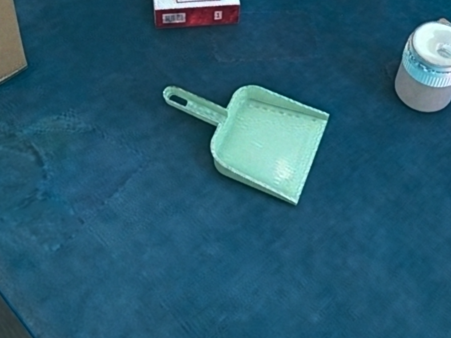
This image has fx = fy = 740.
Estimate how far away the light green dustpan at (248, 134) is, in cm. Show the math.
Physical size ~ 17.6 cm
Edge pixels: (166, 101), (313, 160)
Apparent size = sqrt((313 - 166)**2 + (160 - 101)**2) = 158 px
Distance = focal length * physical size / apparent size = 740 * 17.6 / 158 = 82.4 cm
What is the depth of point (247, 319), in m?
0.707
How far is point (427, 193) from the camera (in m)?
0.807
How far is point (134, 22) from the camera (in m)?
0.931
